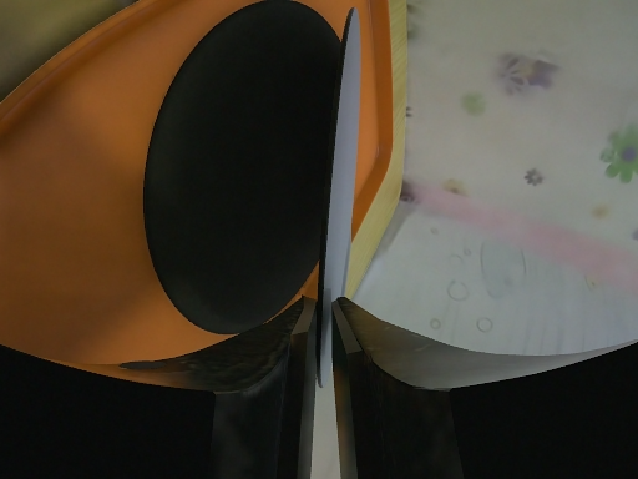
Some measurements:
The black trivet near (333, 160) sits 71 millimeters from the camera.
Point (300, 14) sits 126 millimeters from the camera.
Point (285, 182) sits 165 millimeters from the camera.
